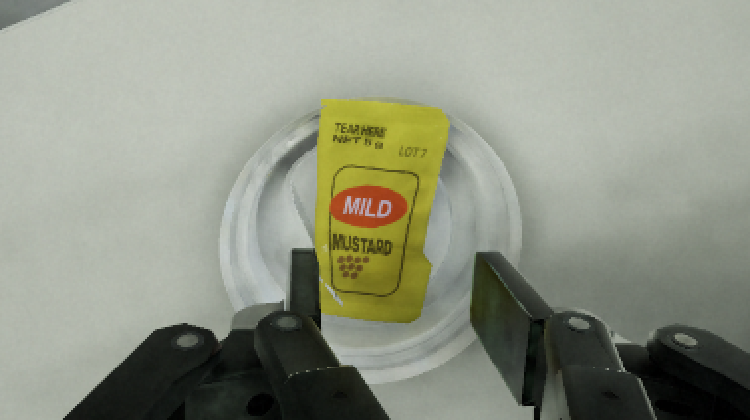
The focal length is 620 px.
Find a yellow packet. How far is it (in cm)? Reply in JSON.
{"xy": [358, 145], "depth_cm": 18.1}
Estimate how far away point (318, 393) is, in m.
0.09
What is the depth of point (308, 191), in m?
0.20
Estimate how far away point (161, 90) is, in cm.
19.3
